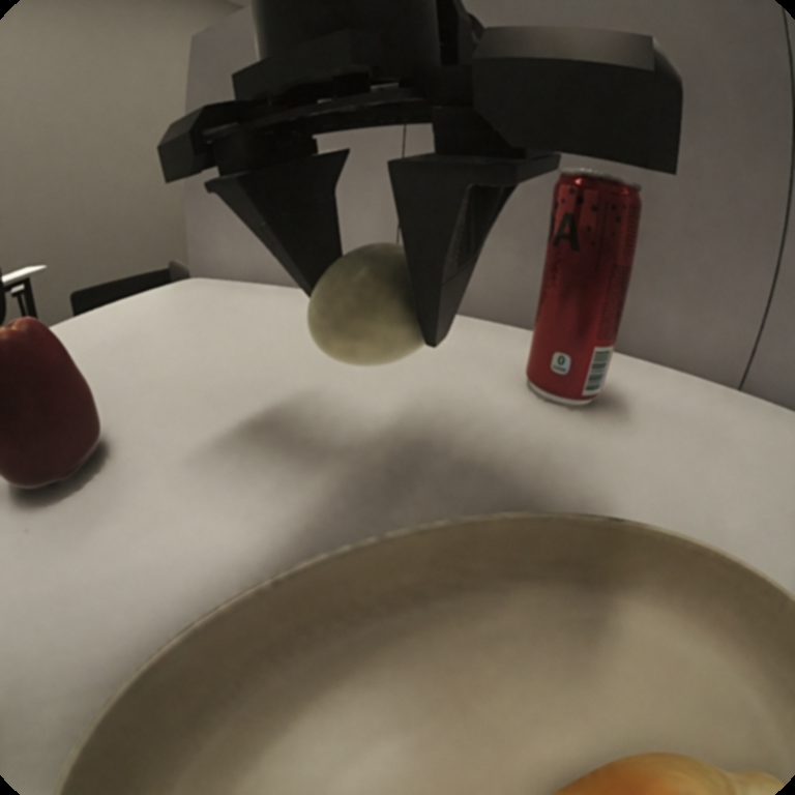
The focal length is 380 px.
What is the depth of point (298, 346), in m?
0.297
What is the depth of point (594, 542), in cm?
10.2
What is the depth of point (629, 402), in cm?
24.0
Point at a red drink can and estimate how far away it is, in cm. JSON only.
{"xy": [587, 340], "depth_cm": 20.5}
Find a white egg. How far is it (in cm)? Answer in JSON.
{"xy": [364, 317], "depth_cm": 11.8}
